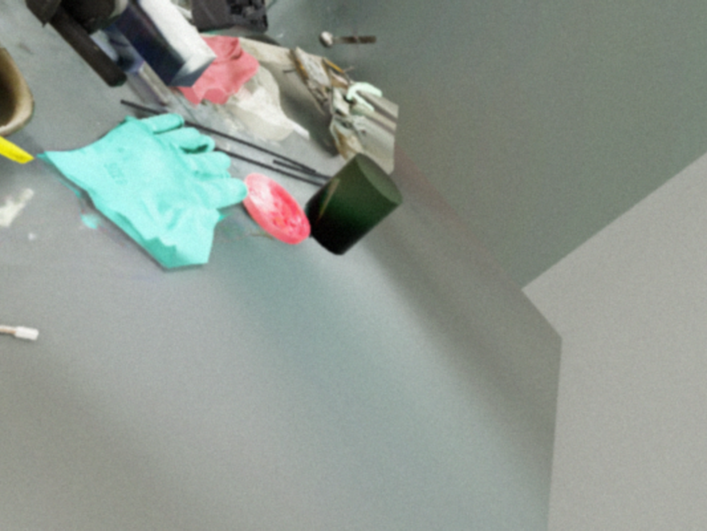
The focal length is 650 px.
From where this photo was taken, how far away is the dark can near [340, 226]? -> 33.4 in
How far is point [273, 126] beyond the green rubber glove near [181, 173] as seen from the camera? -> 10.5 in
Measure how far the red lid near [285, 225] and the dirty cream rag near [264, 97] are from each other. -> 9.2 in
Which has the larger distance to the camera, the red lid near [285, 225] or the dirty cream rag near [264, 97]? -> the dirty cream rag
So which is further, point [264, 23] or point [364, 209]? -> point [364, 209]
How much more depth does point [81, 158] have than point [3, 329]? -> 7.0 in
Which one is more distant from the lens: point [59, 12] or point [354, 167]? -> point [354, 167]
